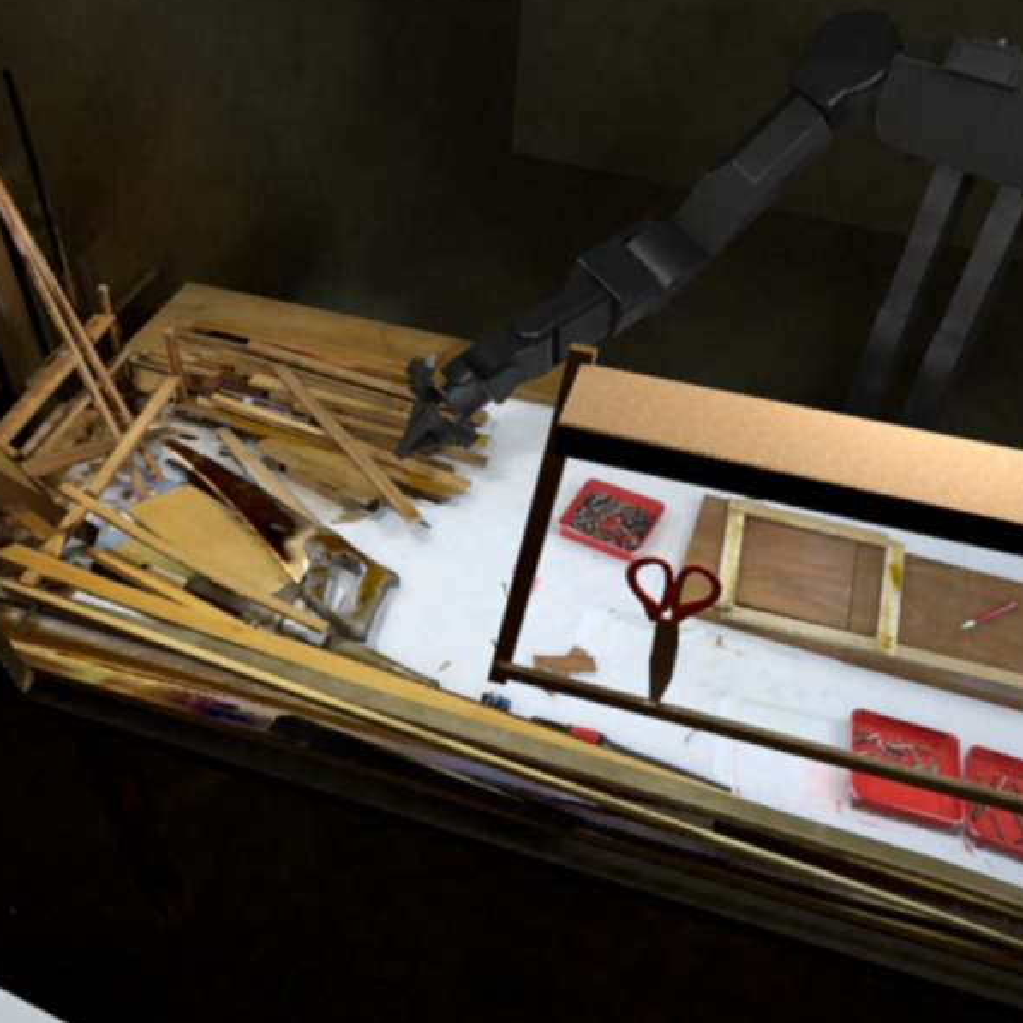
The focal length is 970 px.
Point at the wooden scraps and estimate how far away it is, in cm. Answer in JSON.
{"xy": [69, 430], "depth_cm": 141.8}
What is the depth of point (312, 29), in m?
2.43
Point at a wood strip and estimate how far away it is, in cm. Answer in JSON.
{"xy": [239, 335], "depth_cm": 159.1}
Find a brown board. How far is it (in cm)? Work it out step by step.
Location: (789, 573)
Edges: (738, 558), (851, 584)
Apparent size = √((851 - 738)² + (584 - 558)²) = 116 px
True size ≈ 14.4 cm
Depth = focal length · true size / apparent size = 970 · 14.4 / 116 = 120.4 cm
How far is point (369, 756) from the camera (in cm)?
104.5
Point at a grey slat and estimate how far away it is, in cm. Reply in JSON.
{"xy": [862, 847], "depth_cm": 93.7}
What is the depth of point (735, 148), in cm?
136.2
